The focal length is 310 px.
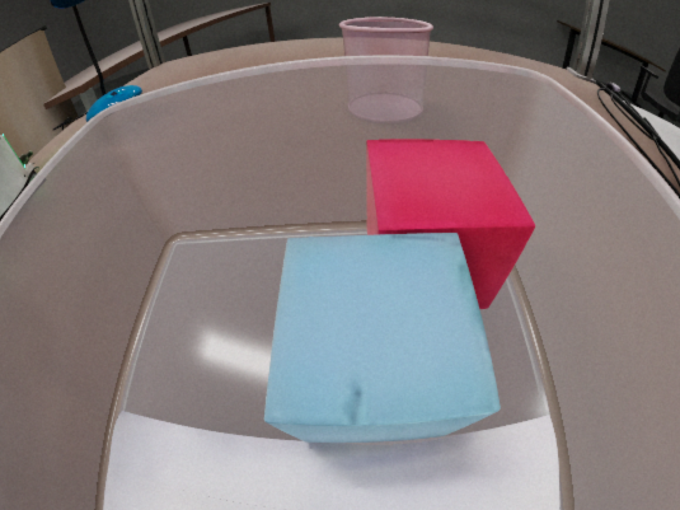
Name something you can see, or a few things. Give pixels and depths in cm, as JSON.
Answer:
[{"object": "red block", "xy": [489, 229], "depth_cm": 10.1}, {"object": "blue desk lamp", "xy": [132, 92], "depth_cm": 46.0}, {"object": "blue block", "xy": [404, 317], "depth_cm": 8.3}]

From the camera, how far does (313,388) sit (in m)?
0.071

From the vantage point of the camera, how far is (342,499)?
0.314 feet

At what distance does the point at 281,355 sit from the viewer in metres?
0.078

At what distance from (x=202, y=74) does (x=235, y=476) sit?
0.641 meters

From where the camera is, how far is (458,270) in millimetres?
91

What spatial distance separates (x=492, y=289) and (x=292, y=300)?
96 millimetres

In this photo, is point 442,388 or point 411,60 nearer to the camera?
point 442,388

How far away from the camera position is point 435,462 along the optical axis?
102mm

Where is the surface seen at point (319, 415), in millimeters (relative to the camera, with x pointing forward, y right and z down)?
(67, -5, 39)

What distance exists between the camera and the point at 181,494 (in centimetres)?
9.3

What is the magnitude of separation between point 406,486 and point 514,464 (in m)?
0.047

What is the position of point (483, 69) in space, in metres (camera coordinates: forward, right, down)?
(0.115, 0.068, -0.087)

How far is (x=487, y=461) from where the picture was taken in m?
0.098

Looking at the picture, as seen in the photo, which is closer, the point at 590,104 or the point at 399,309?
the point at 399,309

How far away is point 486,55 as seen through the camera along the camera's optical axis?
0.496 meters

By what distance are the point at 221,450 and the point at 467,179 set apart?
157 mm

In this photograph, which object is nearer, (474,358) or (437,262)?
(474,358)
